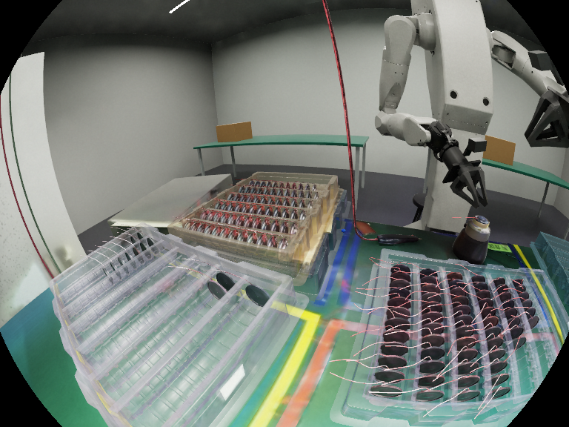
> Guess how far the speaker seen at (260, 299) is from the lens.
0.264 m.
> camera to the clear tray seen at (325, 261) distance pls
0.384 m.
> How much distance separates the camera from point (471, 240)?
0.334 m.
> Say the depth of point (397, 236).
0.448 m.
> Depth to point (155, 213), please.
0.504 m.
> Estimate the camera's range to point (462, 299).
0.234 m.
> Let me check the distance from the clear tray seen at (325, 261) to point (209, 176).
0.596 m.
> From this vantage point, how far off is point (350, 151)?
0.339 m.
